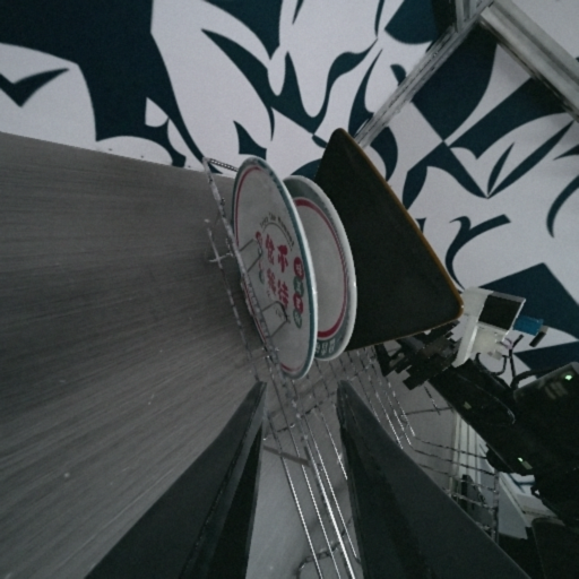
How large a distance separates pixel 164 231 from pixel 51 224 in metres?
0.098

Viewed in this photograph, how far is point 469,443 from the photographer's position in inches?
18.69

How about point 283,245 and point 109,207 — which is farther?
point 109,207

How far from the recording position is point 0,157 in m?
0.197

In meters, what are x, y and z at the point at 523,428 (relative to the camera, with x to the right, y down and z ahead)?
(0.235, 0.139, 0.201)

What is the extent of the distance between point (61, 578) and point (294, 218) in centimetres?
25.4

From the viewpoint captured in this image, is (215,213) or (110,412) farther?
(215,213)

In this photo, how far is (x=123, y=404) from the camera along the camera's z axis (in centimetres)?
16.9

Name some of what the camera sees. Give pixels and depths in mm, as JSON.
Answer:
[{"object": "metal wire dish rack", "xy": [278, 451], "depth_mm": 167}]

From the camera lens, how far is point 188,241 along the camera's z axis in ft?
0.918

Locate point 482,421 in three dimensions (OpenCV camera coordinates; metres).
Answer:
(0.212, 0.145, 0.219)

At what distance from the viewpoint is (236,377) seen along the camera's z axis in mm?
234

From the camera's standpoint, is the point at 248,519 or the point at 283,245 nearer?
the point at 248,519

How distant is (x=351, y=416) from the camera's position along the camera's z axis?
0.068 metres

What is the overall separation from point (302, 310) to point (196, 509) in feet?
0.441

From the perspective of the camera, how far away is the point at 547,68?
33.0cm

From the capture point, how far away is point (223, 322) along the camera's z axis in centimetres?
25.5

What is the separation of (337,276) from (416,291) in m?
0.066
